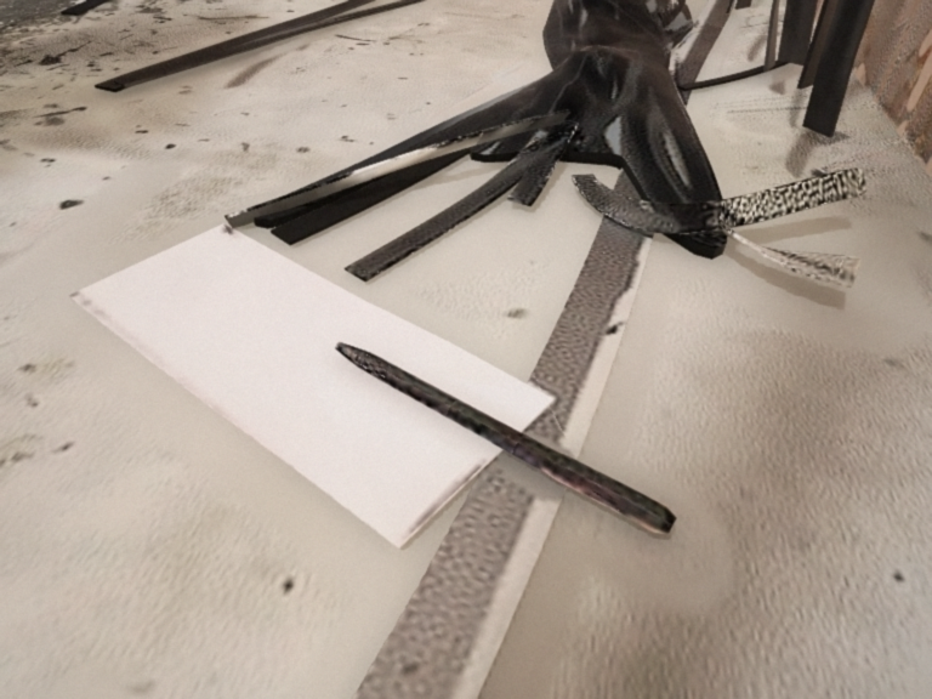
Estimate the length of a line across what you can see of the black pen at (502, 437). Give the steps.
Physical span ≈ 12.8 cm
Edges: (337, 351), (673, 526)
Apparent span = √((673 - 337)² + (526 - 351)²) = 379 px
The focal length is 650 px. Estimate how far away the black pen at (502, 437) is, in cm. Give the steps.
Distance = focal length · physical span / apparent span = 650 · 12.8 / 379 = 22.0 cm
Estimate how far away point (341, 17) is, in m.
0.58
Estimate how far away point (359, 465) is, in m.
0.21
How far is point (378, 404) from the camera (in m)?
0.23
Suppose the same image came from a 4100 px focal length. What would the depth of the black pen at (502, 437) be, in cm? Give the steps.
Distance = focal length · physical span / apparent span = 4100 · 12.8 / 379 = 138.5 cm
